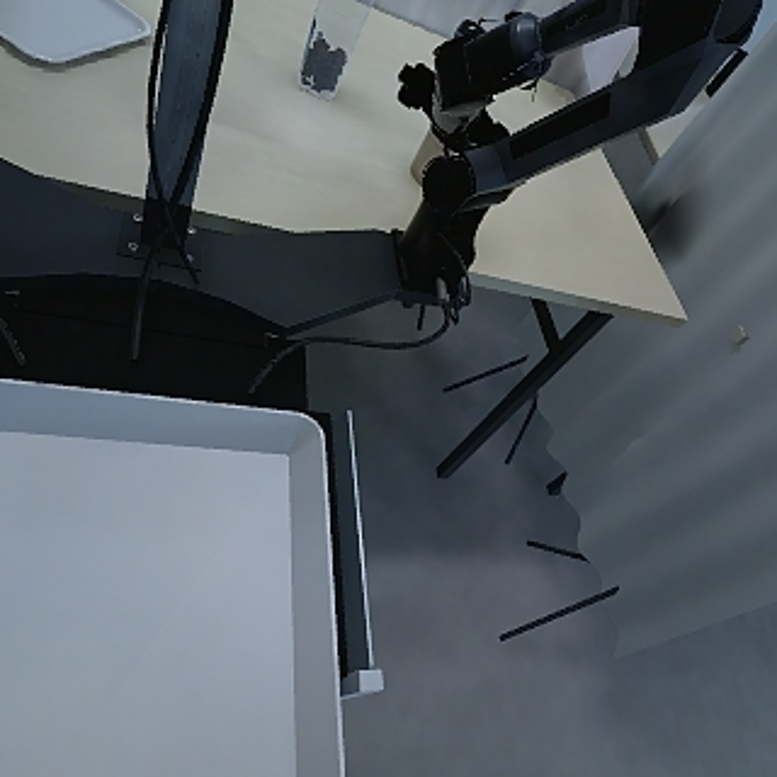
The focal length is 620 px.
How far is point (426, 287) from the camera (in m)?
0.751
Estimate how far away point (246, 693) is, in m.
0.448
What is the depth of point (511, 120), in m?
1.236
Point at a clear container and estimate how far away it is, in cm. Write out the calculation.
Pixel: (319, 69)
Opposite edges: (308, 33), (351, 50)
Apparent size = √((351 - 308)² + (50 - 33)²) = 46 px
True size ≈ 6.4 cm
Distance from the camera = focal length · true size / apparent size = 620 · 6.4 / 46 = 86.3 cm
